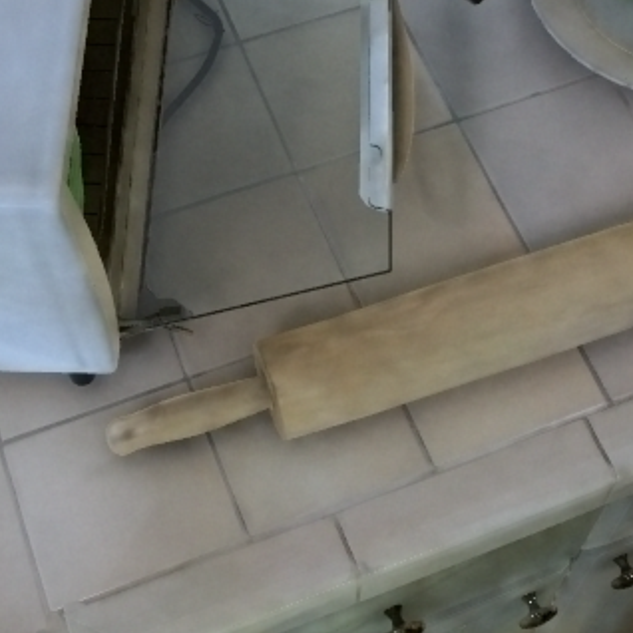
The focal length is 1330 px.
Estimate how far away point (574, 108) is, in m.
0.879
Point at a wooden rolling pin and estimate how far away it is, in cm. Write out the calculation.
Location: (307, 359)
Edges: (457, 276), (488, 375)
Size in pixels = √((488 − 457)² + (375 − 276)²) = 104 px
True size ≈ 5.9 cm
Distance = focal length × true size ÷ size in pixels = 1330 × 5.9 ÷ 104 = 75.5 cm
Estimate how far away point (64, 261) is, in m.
0.633
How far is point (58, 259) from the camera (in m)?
0.632
